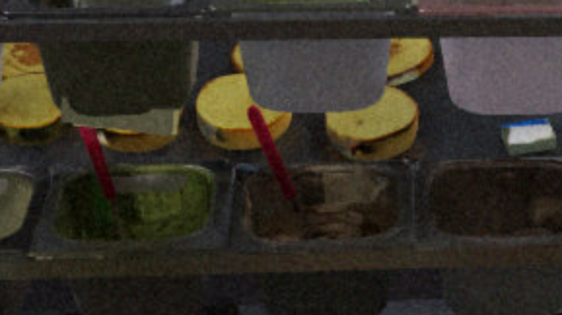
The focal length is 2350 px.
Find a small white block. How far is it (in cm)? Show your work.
Pixel: (533, 133)
Opposite edges: (503, 141), (554, 132)
Size in pixels = sqrt((554 - 503)^2 + (141 - 132)^2) = 52 px
Real size: about 5.2 cm
Distance = focal length * real size / size in pixels = 2350 * 5.2 / 52 = 235.0 cm
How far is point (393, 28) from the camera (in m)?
1.858
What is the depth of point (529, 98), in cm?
191.8
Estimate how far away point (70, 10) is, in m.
1.847
